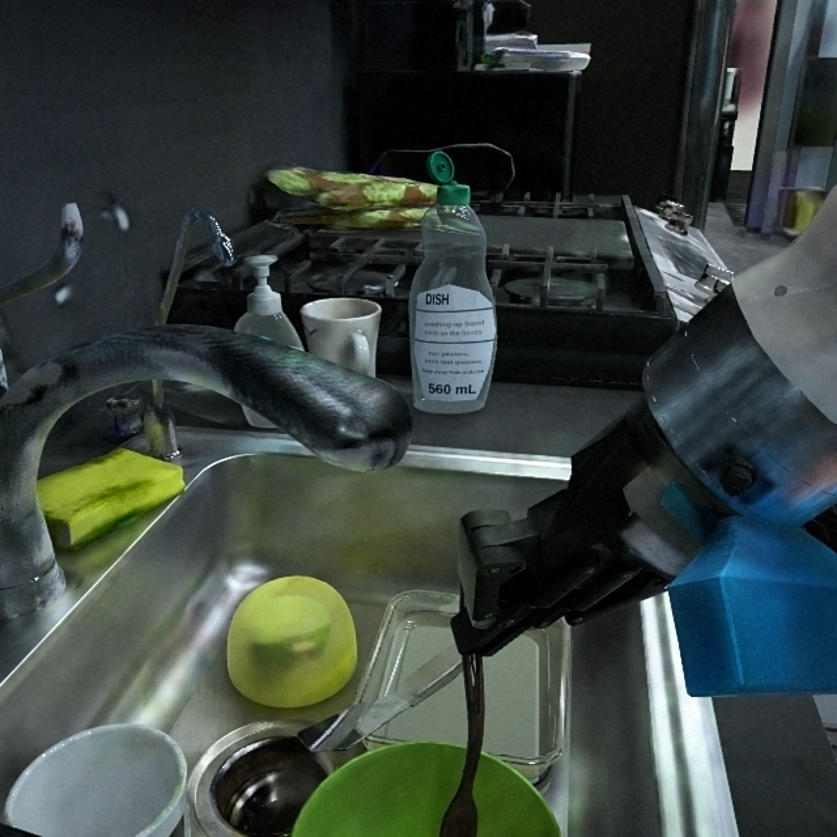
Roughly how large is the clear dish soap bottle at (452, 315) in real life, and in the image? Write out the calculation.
Actual span: about 25.1 cm
Edges: (446, 154), (456, 414)
Span in the image = sqrt((456 - 446)^2 + (414 - 154)^2) = 260 px
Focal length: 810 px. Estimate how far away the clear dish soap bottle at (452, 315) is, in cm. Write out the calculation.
Depth = focal length * actual span / span in the image = 810 * 25.1 / 260 = 78.2 cm
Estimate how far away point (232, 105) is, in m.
1.093
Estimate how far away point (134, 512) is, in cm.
61.9
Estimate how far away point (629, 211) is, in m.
1.350
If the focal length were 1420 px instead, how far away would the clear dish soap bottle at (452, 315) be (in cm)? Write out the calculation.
Depth = focal length * actual span / span in the image = 1420 * 25.1 / 260 = 137.1 cm
